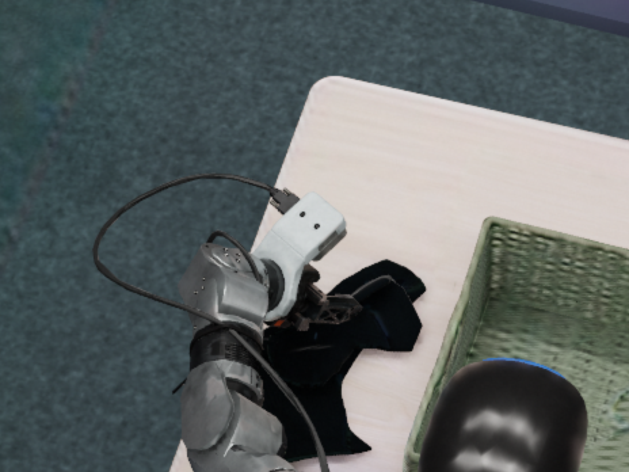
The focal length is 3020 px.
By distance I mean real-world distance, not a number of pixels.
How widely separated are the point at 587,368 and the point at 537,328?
6.2cm

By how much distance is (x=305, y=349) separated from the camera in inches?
108.55

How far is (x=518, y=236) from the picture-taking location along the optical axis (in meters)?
2.732

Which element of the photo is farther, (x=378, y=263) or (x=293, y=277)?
(x=378, y=263)

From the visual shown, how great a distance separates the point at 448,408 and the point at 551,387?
0.250 feet

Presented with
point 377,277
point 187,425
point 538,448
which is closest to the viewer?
point 538,448

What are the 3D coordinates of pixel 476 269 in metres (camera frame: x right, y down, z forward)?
(0.145, 0.030, 2.695)

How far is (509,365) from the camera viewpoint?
7.099 ft

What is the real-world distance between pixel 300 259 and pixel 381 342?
160mm

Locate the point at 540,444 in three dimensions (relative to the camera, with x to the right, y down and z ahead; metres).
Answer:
(0.158, 0.145, 2.105)

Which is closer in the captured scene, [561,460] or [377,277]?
[561,460]

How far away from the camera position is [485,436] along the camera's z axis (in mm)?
2103

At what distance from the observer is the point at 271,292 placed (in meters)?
2.655

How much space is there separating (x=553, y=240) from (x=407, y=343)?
17.2 cm

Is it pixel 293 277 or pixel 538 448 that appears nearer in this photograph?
pixel 538 448

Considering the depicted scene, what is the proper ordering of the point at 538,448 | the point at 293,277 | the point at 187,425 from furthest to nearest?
the point at 293,277 > the point at 187,425 > the point at 538,448

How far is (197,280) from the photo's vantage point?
2.598 meters

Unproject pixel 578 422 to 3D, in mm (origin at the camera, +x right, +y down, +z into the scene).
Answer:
(188, 133, 2146)

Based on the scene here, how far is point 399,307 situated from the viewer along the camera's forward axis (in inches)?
110.14

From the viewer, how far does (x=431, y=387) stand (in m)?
2.622

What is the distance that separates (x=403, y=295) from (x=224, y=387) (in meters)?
0.374

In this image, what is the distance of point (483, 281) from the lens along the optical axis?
9.090ft

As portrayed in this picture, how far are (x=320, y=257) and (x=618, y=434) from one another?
12.55 inches
